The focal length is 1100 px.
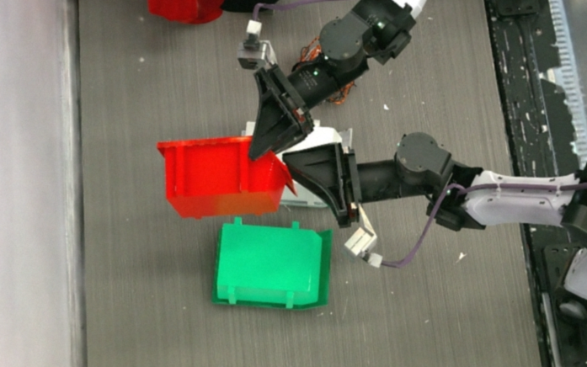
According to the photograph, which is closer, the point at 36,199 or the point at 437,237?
the point at 36,199

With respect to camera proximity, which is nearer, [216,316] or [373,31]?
[373,31]

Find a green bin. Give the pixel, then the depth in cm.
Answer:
[296,284], 164.8 cm

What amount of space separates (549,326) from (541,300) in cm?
4.3

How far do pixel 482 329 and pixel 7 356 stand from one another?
0.76 m

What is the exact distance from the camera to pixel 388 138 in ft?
5.95

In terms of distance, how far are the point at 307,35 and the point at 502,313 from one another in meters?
0.57

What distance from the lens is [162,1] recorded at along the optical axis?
1689 millimetres

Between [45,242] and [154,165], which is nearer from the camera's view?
[45,242]

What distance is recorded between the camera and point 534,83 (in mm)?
1846

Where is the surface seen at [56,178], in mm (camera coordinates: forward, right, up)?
(1740, -378, 9)

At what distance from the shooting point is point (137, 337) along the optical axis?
169.7 cm

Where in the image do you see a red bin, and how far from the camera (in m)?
(216,190), 1.486 m

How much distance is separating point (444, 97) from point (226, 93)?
0.36m

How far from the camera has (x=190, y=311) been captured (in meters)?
1.71

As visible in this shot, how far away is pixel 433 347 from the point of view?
1.70 meters

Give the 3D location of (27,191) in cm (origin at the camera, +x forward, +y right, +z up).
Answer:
(149.7, -36.4, -1.1)

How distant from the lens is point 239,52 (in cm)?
152.7

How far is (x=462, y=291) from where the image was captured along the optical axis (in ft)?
5.67
